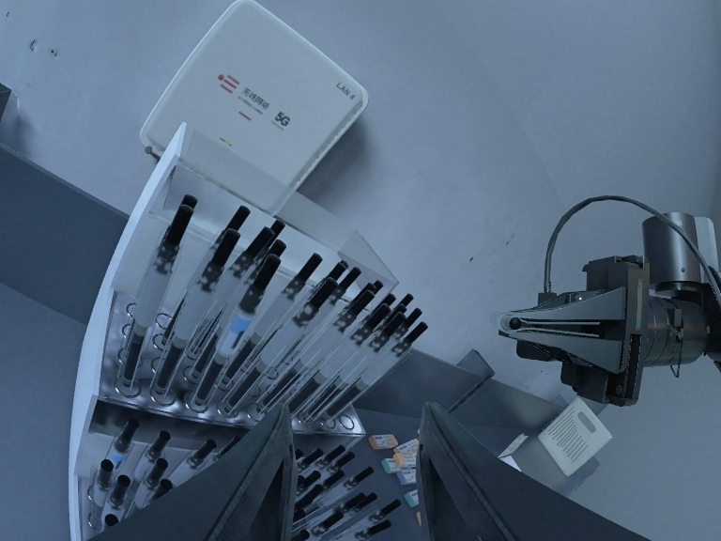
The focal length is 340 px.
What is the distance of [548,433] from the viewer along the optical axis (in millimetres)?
1065

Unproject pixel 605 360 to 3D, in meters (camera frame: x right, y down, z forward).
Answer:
(0.149, 0.055, 0.166)

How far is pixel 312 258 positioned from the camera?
15.9 centimetres

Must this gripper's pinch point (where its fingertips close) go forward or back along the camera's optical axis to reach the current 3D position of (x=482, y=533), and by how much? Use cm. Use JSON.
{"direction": "back", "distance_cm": 5.0}

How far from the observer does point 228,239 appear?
0.113 metres

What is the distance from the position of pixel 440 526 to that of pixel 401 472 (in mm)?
442

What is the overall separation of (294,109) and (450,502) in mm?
319

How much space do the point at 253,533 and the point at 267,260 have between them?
0.090 metres

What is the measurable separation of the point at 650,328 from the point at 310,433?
0.241 meters

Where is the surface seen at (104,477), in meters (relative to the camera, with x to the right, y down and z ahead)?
(-0.103, 0.083, 0.092)

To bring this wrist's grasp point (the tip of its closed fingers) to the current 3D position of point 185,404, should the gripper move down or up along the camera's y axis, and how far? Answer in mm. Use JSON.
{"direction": "down", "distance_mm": 24}

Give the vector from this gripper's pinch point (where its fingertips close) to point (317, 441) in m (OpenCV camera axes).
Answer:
(-0.028, 0.074, 0.122)

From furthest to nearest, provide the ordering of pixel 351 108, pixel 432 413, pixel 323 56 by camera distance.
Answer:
pixel 351 108 → pixel 323 56 → pixel 432 413

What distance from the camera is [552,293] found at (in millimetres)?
272

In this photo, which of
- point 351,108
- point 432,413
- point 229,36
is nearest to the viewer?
point 432,413

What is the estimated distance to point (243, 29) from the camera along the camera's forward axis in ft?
0.777

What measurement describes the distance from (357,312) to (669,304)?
0.240m

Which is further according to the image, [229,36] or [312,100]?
[312,100]

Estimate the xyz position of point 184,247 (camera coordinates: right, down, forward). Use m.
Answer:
(-0.101, -0.013, 0.179)

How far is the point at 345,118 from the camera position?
320 millimetres

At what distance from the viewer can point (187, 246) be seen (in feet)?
0.588

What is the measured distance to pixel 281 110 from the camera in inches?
11.46

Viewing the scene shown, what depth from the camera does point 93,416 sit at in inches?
4.71

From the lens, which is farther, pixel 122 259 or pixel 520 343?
pixel 520 343

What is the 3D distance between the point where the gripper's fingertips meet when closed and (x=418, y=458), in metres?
0.021

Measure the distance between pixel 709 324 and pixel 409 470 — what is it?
44.0 cm

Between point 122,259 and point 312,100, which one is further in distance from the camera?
point 312,100
